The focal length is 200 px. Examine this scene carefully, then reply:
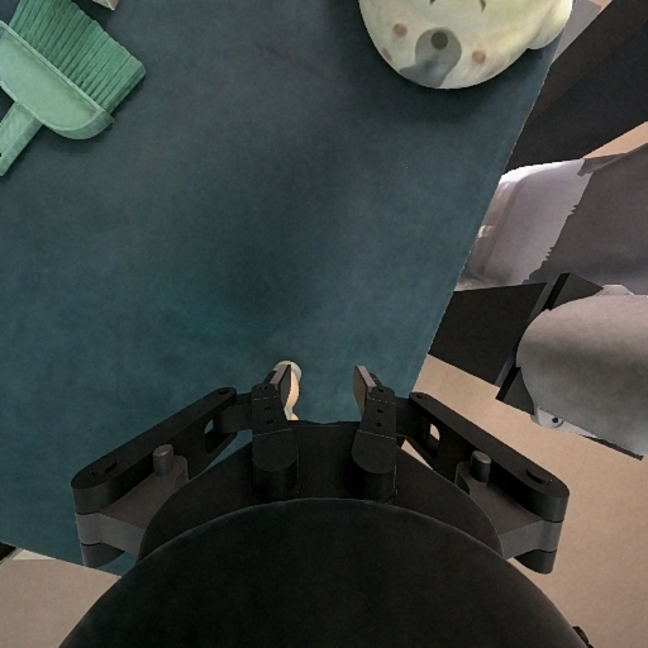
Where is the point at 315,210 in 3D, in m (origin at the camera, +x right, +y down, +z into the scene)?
(-0.009, -0.130, 0.233)

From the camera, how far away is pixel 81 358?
0.809 ft

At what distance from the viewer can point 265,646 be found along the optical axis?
0.048 feet

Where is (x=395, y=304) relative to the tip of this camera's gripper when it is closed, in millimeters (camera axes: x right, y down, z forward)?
(87, -65, 94)

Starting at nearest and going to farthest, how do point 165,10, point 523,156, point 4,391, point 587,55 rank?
point 165,10, point 4,391, point 587,55, point 523,156

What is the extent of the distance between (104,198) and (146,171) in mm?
57

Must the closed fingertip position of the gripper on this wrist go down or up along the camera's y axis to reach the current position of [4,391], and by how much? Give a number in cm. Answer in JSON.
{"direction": "down", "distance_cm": 4.2}

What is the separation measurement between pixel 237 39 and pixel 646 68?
56.3 centimetres

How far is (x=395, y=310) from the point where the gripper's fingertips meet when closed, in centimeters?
14.1

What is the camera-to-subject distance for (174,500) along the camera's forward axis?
1.97 inches

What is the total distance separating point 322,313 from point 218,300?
12.4cm

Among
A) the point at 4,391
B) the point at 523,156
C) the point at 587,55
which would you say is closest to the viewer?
the point at 4,391

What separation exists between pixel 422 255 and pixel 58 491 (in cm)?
54.7

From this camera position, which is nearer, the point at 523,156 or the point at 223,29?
the point at 223,29

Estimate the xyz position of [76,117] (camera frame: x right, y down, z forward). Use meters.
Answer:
(-0.258, -0.216, 0.212)

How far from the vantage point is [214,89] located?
22.0cm

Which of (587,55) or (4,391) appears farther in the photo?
(587,55)

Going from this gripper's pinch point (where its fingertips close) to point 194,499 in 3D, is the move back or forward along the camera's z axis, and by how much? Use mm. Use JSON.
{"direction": "back", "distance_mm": 101}

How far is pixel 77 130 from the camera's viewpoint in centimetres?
21.2

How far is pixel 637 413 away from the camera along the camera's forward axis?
0.17m

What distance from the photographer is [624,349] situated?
0.571 ft

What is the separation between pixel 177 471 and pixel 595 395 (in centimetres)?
32.5

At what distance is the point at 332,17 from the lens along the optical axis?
214 millimetres

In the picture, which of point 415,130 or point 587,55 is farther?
point 587,55

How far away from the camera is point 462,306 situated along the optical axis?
0.38m

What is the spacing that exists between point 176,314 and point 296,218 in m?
0.18

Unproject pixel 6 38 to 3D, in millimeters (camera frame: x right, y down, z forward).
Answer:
(-319, -287, 205)
